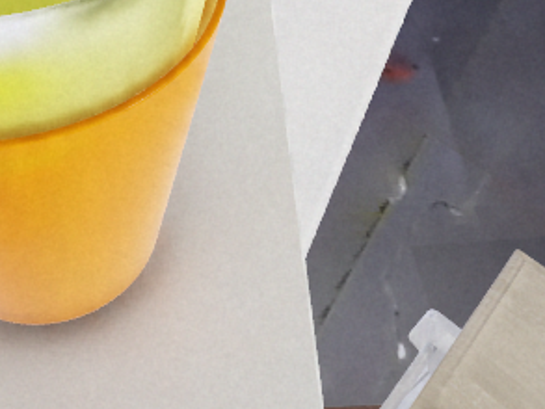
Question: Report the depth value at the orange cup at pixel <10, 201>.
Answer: Somewhere near 99 millimetres.

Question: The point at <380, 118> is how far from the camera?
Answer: 2356 millimetres from the camera.

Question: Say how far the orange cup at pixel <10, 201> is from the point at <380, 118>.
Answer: About 2314 millimetres apart.

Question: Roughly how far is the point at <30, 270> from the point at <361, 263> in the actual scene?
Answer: They're about 1945 millimetres apart.

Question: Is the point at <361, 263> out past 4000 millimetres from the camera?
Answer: No.

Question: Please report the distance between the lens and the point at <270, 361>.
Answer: The camera is 168 millimetres from the point at <270, 361>.

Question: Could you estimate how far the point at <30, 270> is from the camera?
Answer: The camera is 127 millimetres from the point at <30, 270>.

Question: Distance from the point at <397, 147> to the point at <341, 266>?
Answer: approx 513 millimetres

